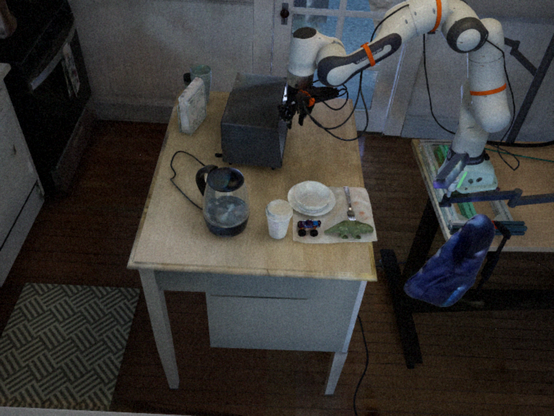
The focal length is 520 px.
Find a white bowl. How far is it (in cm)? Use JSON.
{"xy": [316, 193], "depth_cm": 189.0}
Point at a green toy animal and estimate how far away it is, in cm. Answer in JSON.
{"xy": [356, 226], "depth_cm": 172.5}
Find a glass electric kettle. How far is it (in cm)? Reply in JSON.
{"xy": [232, 204], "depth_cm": 163.3}
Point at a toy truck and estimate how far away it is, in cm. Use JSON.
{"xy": [306, 224], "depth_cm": 173.4}
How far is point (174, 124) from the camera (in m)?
2.17
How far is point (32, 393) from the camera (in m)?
2.24
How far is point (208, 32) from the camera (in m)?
3.21
